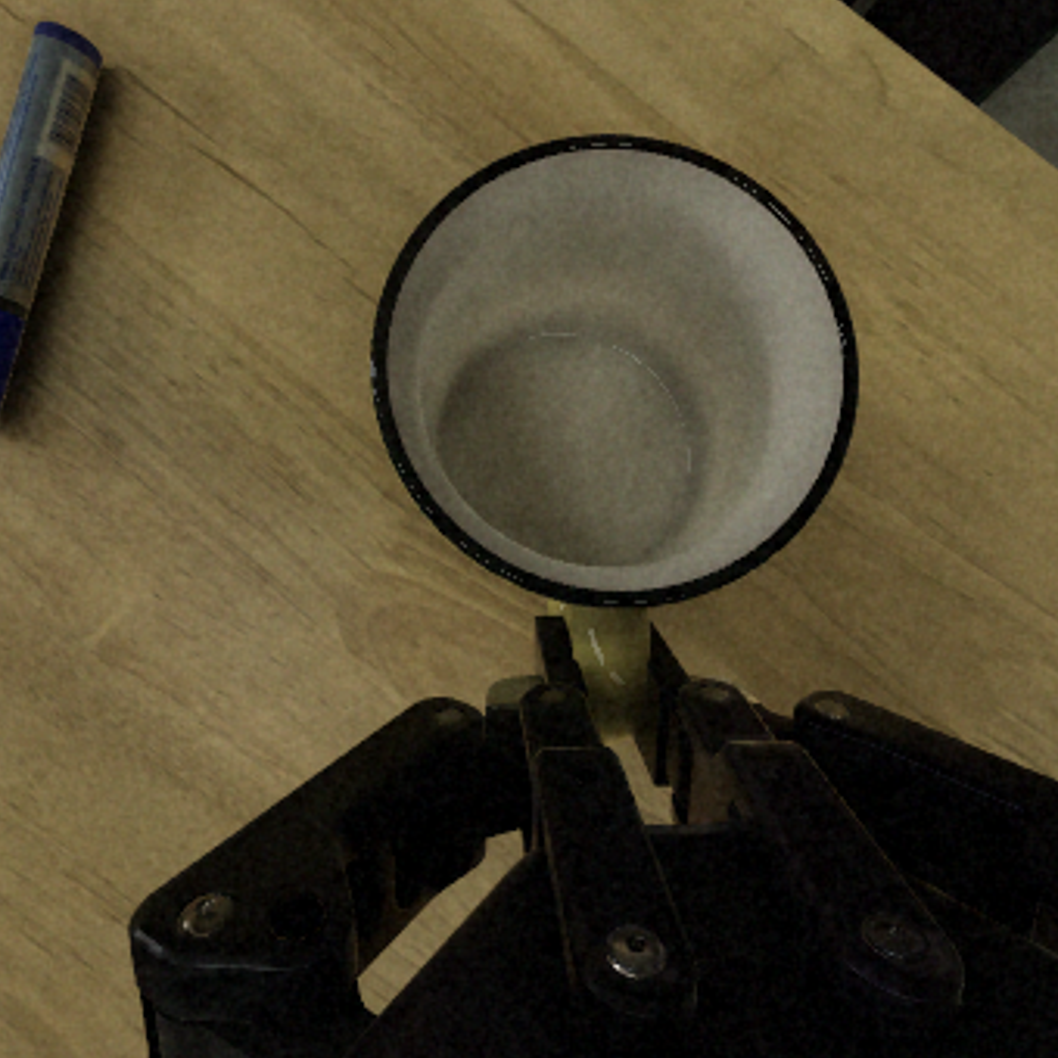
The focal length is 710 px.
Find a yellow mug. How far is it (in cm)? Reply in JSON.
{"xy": [648, 440], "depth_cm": 21.7}
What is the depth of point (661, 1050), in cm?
6.5
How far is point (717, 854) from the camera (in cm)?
8.9
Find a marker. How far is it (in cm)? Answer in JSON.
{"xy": [1, 272], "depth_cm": 21.5}
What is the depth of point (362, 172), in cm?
23.6
